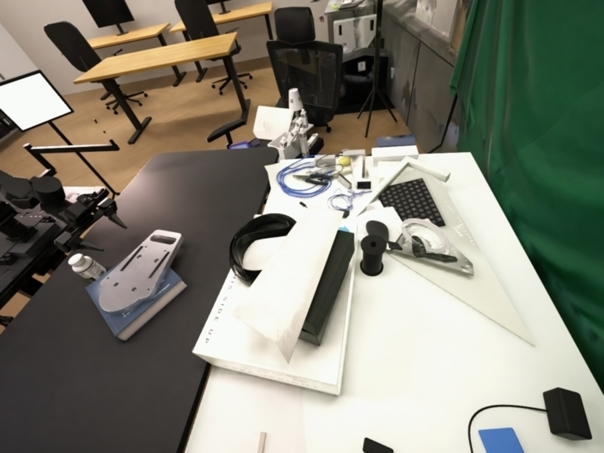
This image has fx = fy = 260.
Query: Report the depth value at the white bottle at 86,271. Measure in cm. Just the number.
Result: 82.4
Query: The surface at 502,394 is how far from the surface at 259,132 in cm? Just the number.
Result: 168.8
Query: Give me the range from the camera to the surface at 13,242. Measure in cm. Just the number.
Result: 94.5
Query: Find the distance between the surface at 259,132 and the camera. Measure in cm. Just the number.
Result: 173.2
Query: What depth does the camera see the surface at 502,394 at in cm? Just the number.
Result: 53.9
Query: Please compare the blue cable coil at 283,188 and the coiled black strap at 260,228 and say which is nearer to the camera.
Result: coiled black strap
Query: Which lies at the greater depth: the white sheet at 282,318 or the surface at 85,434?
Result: surface at 85,434
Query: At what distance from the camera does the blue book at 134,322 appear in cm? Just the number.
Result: 71.2
